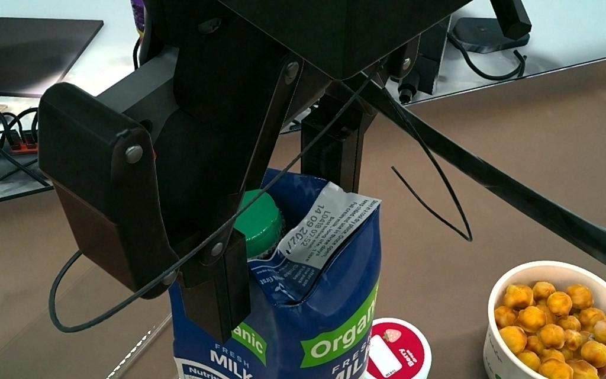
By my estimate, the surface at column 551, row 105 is 0.78 meters from the camera.
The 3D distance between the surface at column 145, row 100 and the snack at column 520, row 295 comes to 0.45 meters.
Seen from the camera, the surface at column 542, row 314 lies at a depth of 0.52 meters.
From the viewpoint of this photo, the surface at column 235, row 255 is 0.21 meters away.
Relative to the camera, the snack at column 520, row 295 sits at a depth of 0.53 meters.
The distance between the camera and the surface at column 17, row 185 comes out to 0.70 meters.
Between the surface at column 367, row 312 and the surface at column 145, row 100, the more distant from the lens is the surface at column 367, row 312.
